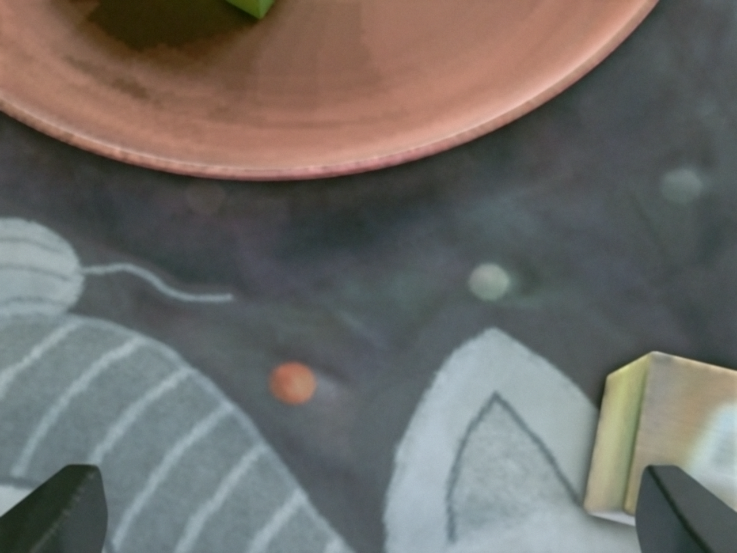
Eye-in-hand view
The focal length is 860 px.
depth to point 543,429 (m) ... 0.177
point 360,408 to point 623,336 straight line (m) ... 0.058
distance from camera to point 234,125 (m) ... 0.187
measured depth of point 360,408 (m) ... 0.177
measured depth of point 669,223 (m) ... 0.187
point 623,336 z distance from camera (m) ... 0.183
